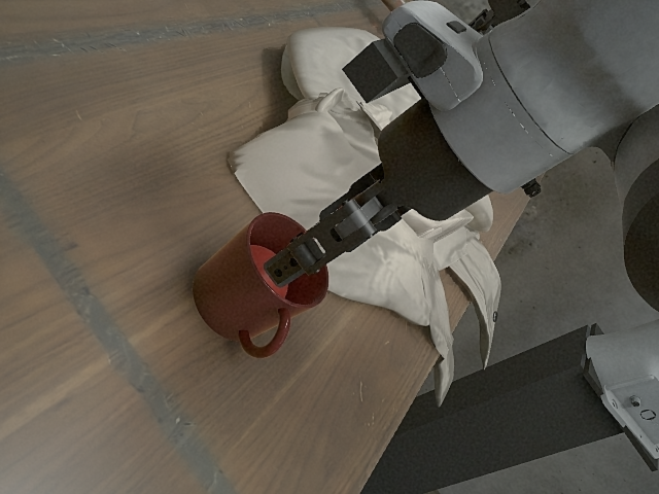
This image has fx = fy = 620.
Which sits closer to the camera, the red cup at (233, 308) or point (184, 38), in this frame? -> the red cup at (233, 308)
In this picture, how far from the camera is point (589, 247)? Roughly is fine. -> 1.53 m
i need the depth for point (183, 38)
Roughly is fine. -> 0.67 m
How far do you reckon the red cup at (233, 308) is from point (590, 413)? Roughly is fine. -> 0.81 m
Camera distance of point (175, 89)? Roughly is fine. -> 0.62 m
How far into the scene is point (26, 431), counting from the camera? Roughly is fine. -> 0.37 m
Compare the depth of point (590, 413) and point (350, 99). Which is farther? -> point (590, 413)
